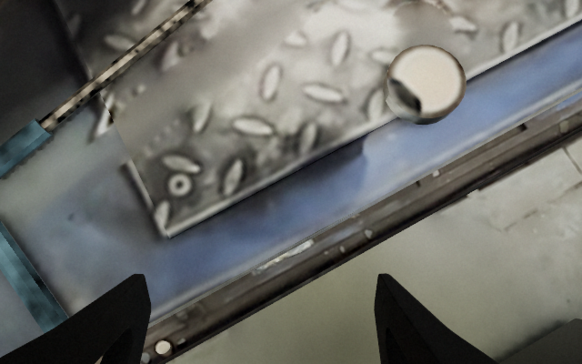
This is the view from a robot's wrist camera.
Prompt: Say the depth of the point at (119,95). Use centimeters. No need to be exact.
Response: 25cm

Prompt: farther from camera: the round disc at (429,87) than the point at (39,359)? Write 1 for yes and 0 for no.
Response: 1

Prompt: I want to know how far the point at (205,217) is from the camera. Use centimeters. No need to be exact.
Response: 23cm

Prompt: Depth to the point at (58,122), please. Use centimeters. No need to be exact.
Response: 24cm

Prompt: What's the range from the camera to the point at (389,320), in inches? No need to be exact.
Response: 4in

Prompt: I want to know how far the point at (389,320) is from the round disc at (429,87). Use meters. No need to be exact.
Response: 0.16m

